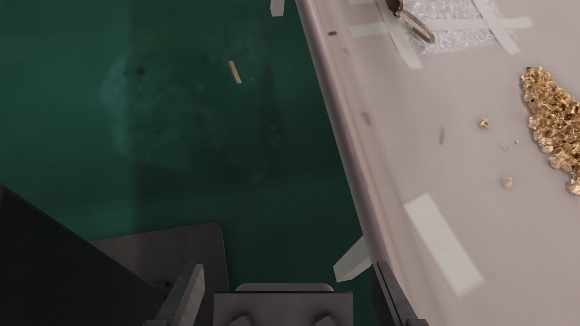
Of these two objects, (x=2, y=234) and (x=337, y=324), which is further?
(x=2, y=234)

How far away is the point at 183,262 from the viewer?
0.998 m

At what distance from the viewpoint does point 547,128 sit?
0.313 m

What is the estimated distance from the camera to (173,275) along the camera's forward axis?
3.220 ft

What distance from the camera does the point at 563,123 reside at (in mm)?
314

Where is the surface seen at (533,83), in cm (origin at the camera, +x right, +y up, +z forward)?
(22.0, 7.2, 33.7)

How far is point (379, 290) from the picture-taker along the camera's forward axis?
6.02 inches

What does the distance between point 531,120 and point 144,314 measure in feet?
2.403

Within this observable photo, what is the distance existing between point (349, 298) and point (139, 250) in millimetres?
1040

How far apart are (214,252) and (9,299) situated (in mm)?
710

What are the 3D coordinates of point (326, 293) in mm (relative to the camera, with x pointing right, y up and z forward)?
(7, -25, 72)

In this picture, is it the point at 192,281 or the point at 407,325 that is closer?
the point at 407,325

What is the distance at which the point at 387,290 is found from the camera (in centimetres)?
15.1

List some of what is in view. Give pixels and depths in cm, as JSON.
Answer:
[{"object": "brown loop strap", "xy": [396, 4], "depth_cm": 35.8}]

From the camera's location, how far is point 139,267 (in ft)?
3.224

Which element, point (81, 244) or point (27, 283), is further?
point (81, 244)

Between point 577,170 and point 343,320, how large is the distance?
1.059 feet

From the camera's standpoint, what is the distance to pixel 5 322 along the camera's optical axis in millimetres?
311
